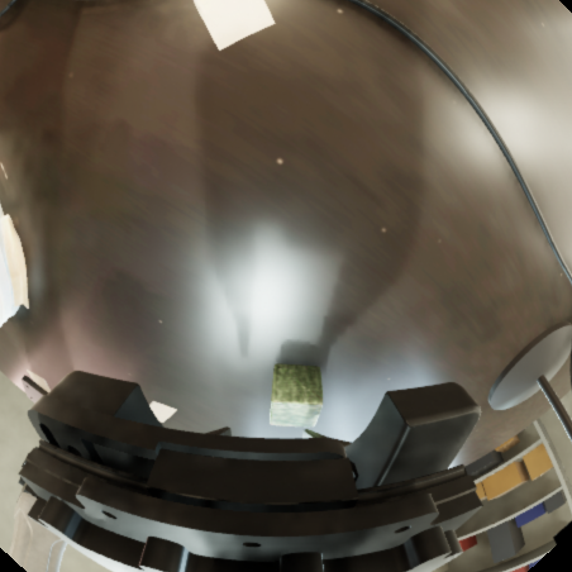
**Question:** If I'm looking through this camera, how far away is the green square block @ (299, 406)?
**Answer:** Relative to the camera, the green square block @ (299, 406) sits at a depth of 14.2 cm.

**Question:** Is the surface at (158, 389) in front of the surface at (280, 306), as seen from the camera?
**Answer:** no

**Question:** Compute the norm of the vector from the surface at (415, 189) to the green square block @ (299, 406).
**Answer:** The green square block @ (299, 406) lies at a distance from the surface at (415, 189) of about 12.7 cm.

**Question:** Work out whether the surface at (377, 198) or the surface at (176, 441) is the more distant one.
**Answer:** From the camera's viewpoint, the farther of the surface at (377, 198) and the surface at (176, 441) is the surface at (377, 198).

**Question:** How far away from the viewer does the surface at (103, 122) sit?
**Answer:** From where the picture was taken, the surface at (103, 122) is about 8.9 cm away.

**Question:** The surface at (415, 189) — depth?
**Answer:** The surface at (415, 189) sits 10.7 cm from the camera.

**Question:** Say the depth of the surface at (223, 120).
**Answer:** The surface at (223, 120) lies at roughly 9.3 cm from the camera.

